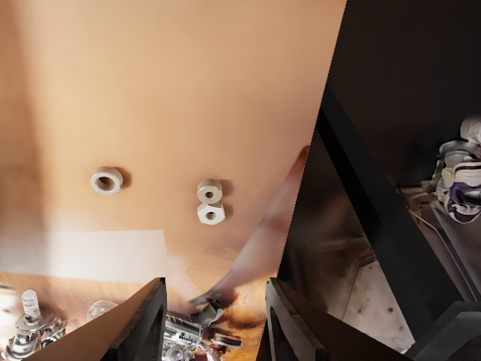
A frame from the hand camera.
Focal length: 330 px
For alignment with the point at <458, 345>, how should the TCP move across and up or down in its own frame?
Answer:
right 0.287 metres, down 0.222 metres
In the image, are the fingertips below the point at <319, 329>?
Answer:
no
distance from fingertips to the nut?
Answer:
0.097 metres
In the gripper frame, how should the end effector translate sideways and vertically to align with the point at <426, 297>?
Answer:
right 0.277 metres, down 0.200 metres
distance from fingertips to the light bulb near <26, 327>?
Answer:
0.257 metres
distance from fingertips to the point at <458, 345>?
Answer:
0.398 metres
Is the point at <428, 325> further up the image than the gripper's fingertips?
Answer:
no
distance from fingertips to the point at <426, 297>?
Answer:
0.408 metres
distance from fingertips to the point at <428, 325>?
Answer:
0.403 metres
